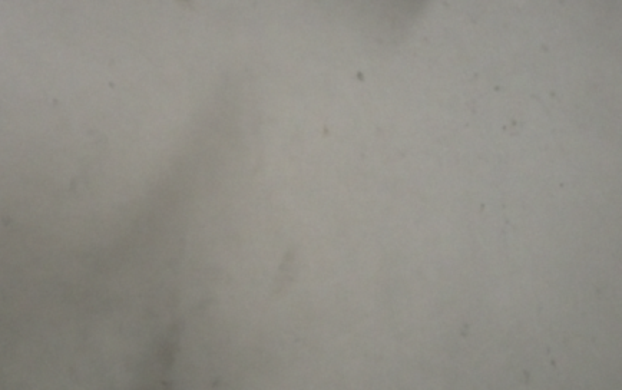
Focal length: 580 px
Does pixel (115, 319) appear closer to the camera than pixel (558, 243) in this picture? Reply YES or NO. YES
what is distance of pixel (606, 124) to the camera 333 mm
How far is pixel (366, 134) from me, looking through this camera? 265 mm
